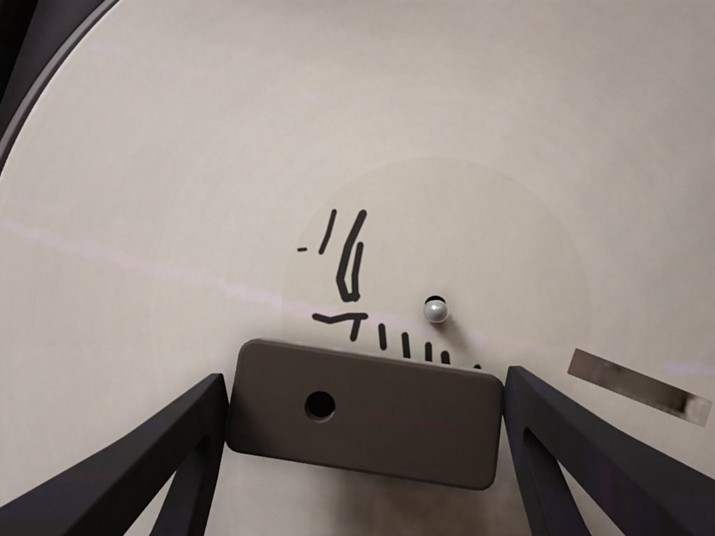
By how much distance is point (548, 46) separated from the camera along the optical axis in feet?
0.49

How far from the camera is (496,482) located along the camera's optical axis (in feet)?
0.45

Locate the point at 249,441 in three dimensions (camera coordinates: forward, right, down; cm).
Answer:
(11.0, -2.7, 4.3)

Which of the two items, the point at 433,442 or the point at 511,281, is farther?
the point at 511,281

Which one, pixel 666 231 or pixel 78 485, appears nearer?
pixel 78 485

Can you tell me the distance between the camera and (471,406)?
111mm

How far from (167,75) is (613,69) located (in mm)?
150

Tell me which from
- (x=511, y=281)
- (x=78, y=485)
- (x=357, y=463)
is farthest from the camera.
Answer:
(x=511, y=281)

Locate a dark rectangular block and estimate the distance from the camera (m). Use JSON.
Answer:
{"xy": [411, 418], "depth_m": 0.111}

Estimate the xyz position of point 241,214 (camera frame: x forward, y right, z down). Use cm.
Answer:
(14.4, -3.8, -1.7)

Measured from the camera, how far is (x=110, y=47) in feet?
0.49

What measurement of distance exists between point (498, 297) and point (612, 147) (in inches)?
2.47

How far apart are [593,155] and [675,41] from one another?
0.05m

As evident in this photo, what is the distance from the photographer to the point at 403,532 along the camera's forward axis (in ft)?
0.44

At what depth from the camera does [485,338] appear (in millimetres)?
140

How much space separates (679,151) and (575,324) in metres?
0.07

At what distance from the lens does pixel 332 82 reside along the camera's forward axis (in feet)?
0.49

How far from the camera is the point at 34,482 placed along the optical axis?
0.14m
